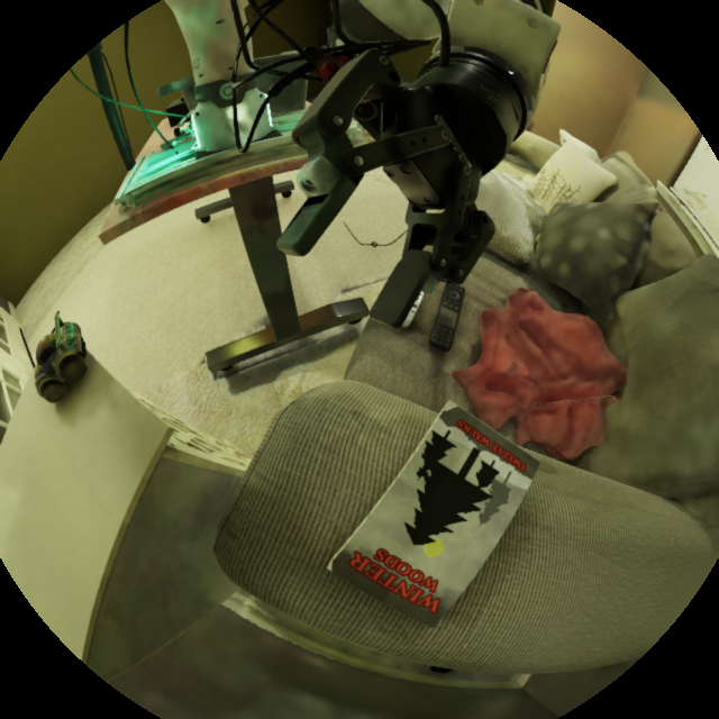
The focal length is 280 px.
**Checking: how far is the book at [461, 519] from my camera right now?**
7.4 in

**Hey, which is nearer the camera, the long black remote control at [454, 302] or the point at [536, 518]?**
The point at [536, 518]

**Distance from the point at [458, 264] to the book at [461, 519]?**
7.4 in

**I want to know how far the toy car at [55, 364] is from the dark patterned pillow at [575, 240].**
45.0 in

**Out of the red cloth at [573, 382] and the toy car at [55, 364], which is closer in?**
The toy car

